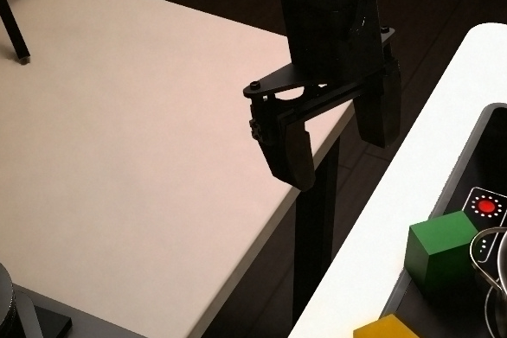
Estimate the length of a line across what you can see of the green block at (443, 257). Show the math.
True size ≈ 4.5 cm
Endpoints: (432, 218), (451, 285)
Size in pixels = √((451 - 432)² + (285 - 218)²) = 70 px
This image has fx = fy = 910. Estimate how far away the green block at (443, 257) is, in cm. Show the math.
Depth = focal length × true size / size in pixels = 910 × 4.5 / 70 = 58.5 cm
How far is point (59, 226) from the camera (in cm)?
75.9
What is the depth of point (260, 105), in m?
0.459
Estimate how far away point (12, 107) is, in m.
0.869
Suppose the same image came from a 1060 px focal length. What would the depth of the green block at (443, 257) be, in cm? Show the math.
Depth = focal length × true size / size in pixels = 1060 × 4.5 / 70 = 68.1 cm
